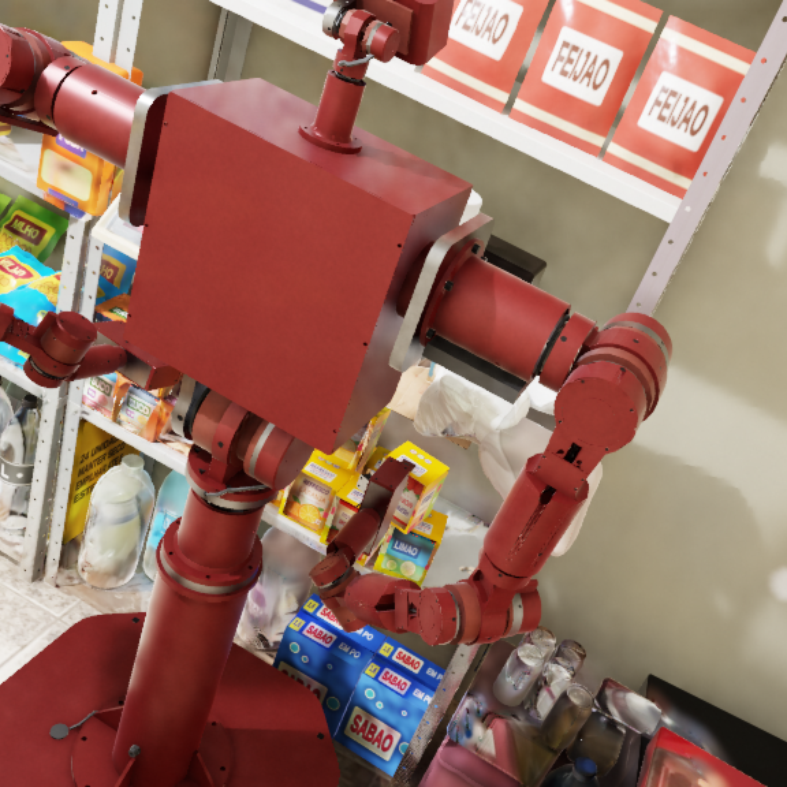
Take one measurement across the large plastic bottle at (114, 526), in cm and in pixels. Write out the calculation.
Real size ≈ 12.7 cm
Endpoints: (86, 519), (146, 534)
Size in the image = √((146 − 86)² + (534 − 519)²) = 62 px
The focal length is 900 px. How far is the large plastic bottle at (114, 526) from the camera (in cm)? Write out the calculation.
Depth = focal length × real size / size in the image = 900 × 12.7 / 62 = 184.4 cm
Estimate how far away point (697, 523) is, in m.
1.713
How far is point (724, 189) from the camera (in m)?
1.465
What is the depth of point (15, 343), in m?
1.223
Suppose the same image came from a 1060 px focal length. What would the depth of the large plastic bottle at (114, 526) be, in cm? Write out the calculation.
Depth = focal length × real size / size in the image = 1060 × 12.7 / 62 = 217.1 cm
